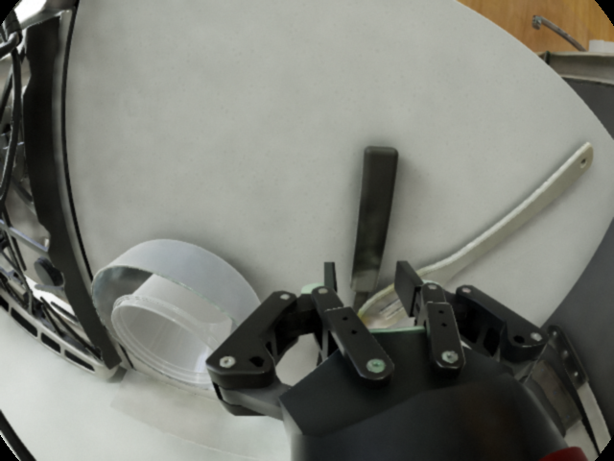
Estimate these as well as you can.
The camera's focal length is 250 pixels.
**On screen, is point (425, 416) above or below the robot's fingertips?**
below

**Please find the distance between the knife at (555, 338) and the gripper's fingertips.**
342 millimeters

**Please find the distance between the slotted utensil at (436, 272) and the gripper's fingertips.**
82 millimeters

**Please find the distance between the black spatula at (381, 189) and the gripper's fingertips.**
58 millimeters

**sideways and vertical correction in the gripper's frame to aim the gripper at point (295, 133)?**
left 49 millimeters, up 93 millimeters

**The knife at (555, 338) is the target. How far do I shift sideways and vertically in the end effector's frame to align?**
right 315 millimeters, down 132 millimeters

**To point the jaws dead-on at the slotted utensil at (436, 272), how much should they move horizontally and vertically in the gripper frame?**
right 73 millimeters, down 16 millimeters

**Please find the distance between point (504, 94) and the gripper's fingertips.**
177 millimeters

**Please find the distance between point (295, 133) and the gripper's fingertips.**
107 millimeters

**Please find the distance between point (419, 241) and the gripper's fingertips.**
67 millimeters

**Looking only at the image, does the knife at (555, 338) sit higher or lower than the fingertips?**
lower

